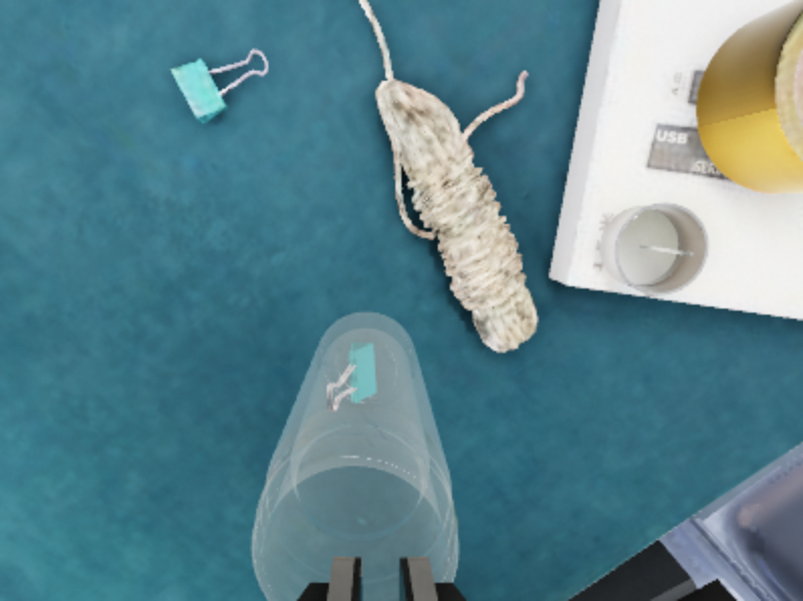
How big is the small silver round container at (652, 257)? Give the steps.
Actual size ≈ 5.0 cm
Edge pixels: (653, 204), (653, 293)
Size in the image = 293 − 204 = 89 px
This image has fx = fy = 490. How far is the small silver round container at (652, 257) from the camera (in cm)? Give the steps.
Distance from the camera = focal length × actual size / size in the image = 490 × 5.0 / 89 = 27.5 cm
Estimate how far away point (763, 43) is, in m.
0.232
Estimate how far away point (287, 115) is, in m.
0.308
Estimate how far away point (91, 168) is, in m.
0.314
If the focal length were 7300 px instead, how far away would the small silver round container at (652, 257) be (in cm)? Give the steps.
Distance from the camera = focal length × actual size / size in the image = 7300 × 5.0 / 89 = 410.1 cm
